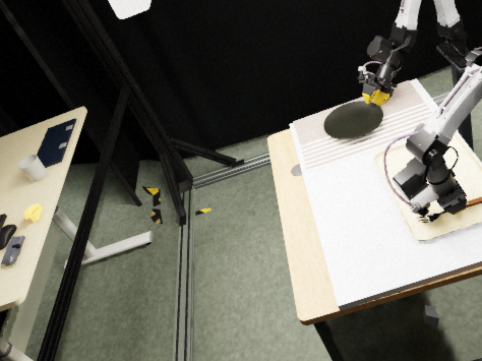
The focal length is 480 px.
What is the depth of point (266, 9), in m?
2.520
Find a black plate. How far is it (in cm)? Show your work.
Pixel: (361, 115)
Endpoints: (324, 130), (382, 110)
Size in pixels = √((382 - 324)² + (130 - 110)²) = 61 px
Physical size ≈ 20.9 cm
Distance from the camera = focal length × physical size / size in pixels = 480 × 20.9 / 61 = 164.5 cm
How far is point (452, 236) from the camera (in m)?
1.210
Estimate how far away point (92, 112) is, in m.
2.715
